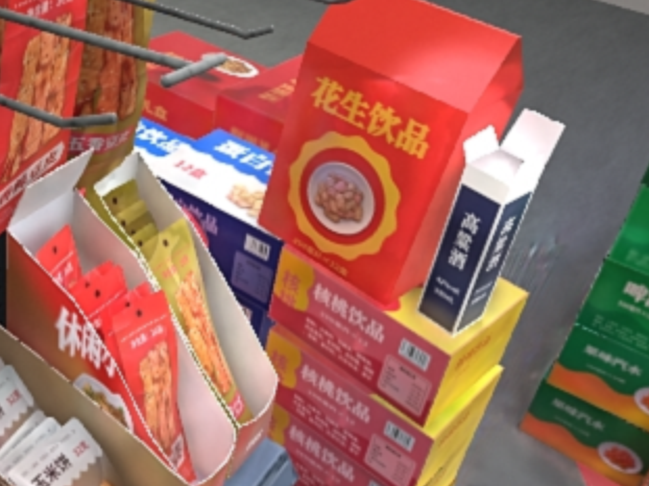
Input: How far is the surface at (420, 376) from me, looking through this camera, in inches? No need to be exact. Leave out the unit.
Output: 42
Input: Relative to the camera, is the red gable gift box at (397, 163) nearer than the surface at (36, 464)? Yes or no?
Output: no
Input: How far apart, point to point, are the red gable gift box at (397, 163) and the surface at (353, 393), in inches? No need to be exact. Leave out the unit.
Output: 13
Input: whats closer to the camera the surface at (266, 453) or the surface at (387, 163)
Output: surface at (266, 453)
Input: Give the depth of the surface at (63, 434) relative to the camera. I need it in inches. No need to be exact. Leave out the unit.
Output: 23
